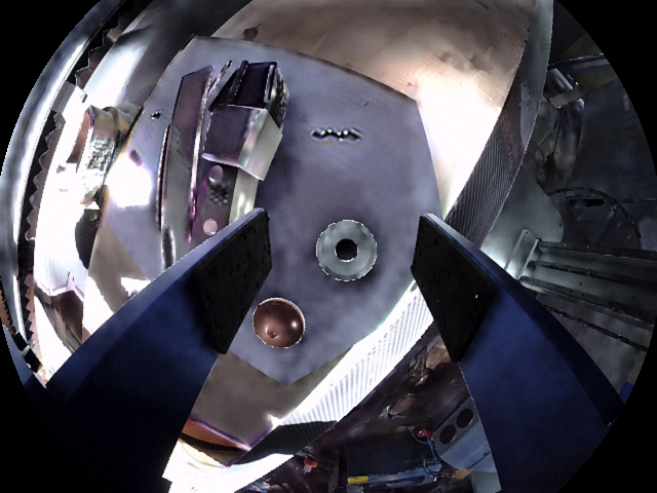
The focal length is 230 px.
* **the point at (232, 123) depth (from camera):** 7.6 centimeters
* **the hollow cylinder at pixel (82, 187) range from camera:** 9.8 centimeters
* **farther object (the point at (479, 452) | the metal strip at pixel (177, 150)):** the point at (479, 452)
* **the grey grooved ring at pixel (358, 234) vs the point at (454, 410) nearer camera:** the grey grooved ring at pixel (358, 234)
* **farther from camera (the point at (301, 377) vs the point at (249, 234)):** the point at (301, 377)
